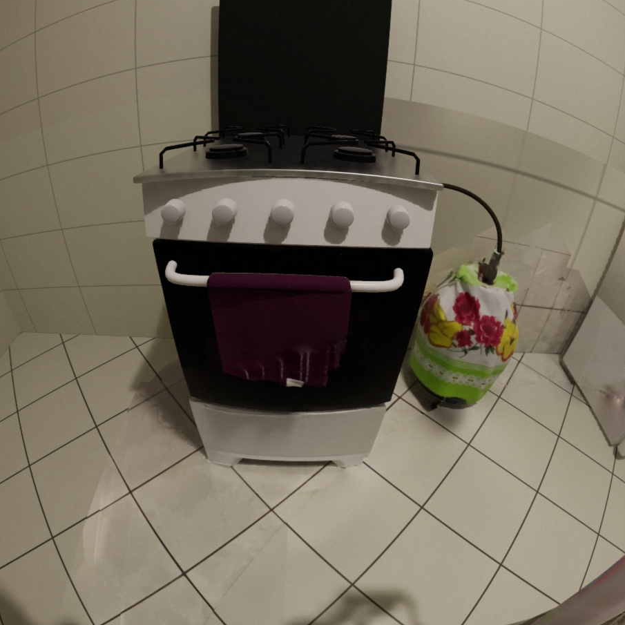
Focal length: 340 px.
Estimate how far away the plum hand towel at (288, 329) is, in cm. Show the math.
True span ≈ 23.1 cm
Opposite edges: (214, 327), (347, 332)
Apparent span = √((347 − 214)² + (332 − 327)²) = 133 px
Depth = focal length × true span / apparent span = 340 × 23.1 / 133 = 59.1 cm
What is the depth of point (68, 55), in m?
0.677
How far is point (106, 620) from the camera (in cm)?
59.1
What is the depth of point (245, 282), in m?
0.510
